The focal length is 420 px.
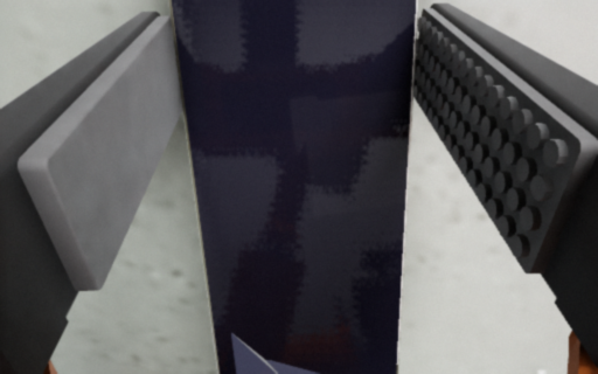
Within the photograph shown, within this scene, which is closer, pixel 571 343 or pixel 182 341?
pixel 571 343

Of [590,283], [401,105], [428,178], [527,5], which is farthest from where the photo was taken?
[428,178]

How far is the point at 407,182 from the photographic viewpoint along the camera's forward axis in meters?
0.11

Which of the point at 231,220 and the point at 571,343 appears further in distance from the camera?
the point at 231,220

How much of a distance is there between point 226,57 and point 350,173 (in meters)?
0.04

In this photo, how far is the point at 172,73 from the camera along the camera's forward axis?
9.3 centimetres

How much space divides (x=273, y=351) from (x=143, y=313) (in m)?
0.07

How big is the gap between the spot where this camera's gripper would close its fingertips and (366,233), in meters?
0.05

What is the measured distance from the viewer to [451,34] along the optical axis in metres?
0.08

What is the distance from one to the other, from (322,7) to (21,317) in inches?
3.12

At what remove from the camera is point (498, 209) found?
0.06m

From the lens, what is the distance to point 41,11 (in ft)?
0.42

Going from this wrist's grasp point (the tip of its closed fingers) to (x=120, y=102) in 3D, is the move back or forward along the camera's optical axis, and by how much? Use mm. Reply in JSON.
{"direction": "back", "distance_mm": 41}

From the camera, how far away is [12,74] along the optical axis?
13.6cm

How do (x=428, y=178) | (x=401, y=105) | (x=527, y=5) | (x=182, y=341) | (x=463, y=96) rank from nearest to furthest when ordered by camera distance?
(x=463, y=96) → (x=401, y=105) → (x=527, y=5) → (x=428, y=178) → (x=182, y=341)

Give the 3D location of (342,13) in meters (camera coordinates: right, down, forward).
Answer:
(0.010, -0.038, 0.093)

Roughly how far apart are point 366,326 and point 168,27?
3.66 inches

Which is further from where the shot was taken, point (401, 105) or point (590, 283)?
point (401, 105)

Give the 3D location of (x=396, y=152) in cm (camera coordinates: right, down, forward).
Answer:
(2.4, -0.8, 10.4)

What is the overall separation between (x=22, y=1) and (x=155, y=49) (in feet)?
0.25

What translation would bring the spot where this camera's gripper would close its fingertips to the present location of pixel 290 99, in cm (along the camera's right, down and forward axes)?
(-0.1, 1.4, -0.6)

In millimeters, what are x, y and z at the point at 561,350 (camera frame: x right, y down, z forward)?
(106, 66, 172)

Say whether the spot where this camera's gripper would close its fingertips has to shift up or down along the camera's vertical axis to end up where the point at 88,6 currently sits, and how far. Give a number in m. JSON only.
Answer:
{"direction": "up", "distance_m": 0.020}

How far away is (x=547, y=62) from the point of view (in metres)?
0.06

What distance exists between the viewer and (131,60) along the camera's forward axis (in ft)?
0.23

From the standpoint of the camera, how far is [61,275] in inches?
2.03
